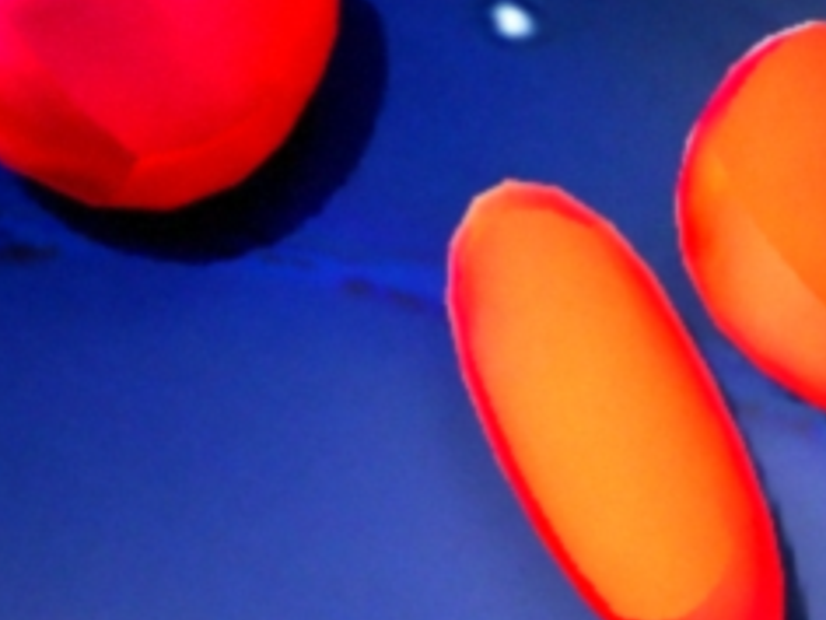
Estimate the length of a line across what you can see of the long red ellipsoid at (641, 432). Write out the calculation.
True size ≈ 4.1 cm
Edges: (514, 496), (720, 393)
Size in the image = √((720 − 514)² + (496 − 393)²) = 230 px
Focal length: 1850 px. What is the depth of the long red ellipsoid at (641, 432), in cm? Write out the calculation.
Distance from the camera = focal length × true size ÷ size in the image = 1850 × 4.1 ÷ 230 = 33.0 cm
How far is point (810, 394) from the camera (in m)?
0.33
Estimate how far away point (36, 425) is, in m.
0.33
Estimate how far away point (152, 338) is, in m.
0.34
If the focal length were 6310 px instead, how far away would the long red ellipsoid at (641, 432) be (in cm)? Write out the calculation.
Distance from the camera = focal length × true size ÷ size in the image = 6310 × 4.1 ÷ 230 = 112.5 cm
